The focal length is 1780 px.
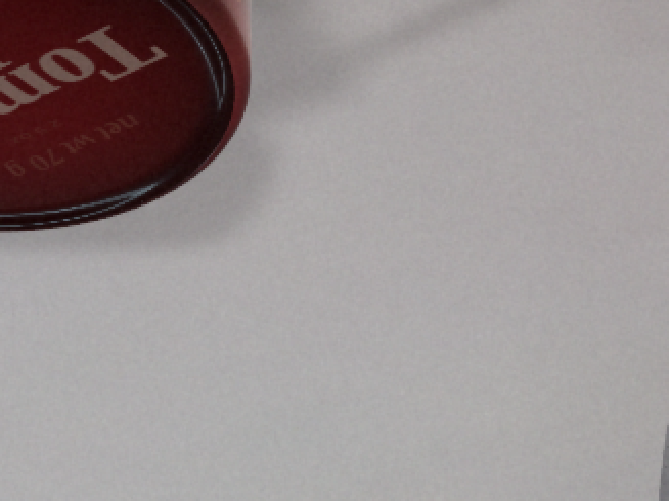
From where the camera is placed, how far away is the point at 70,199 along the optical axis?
7.08 inches

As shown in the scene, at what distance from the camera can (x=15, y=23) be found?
0.155m

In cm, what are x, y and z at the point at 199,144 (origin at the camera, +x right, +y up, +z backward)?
(-1.3, 1.0, -17.1)

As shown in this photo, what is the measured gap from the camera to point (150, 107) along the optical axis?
16.6 cm

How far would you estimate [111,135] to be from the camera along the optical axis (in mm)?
170

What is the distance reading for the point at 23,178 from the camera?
6.94 inches

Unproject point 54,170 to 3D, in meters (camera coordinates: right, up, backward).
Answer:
(-0.028, 0.008, -0.175)

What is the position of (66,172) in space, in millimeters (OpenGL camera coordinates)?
(-27, 8, -176)

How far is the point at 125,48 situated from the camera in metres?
0.158

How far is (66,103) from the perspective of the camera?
0.165m

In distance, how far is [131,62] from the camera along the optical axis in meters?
0.160

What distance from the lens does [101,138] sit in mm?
170
